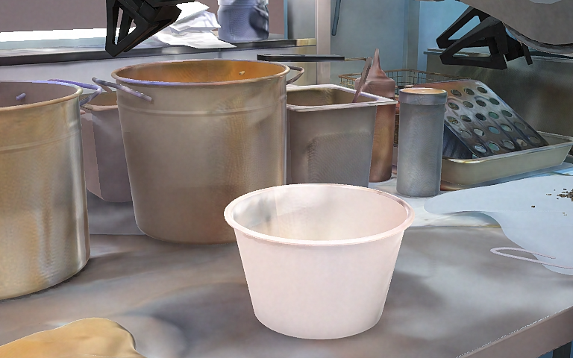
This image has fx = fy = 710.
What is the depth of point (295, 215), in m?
0.713
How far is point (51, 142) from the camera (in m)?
0.681
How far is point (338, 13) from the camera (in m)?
1.300
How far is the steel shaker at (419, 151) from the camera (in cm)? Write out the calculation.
True span ≈ 13.0 cm
Edges: (418, 197), (422, 105)
Span in pixels = √((422 − 418)² + (197 − 105)²) = 92 px
Distance = focal length × true span / span in pixels = 710 × 13.0 / 92 = 100.3 cm
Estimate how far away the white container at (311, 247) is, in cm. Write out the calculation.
True span ≈ 13.3 cm
Edges: (241, 261), (396, 261)
Span in pixels = 396 − 241 = 155 px
Distance = focal length × true span / span in pixels = 710 × 13.3 / 155 = 60.9 cm
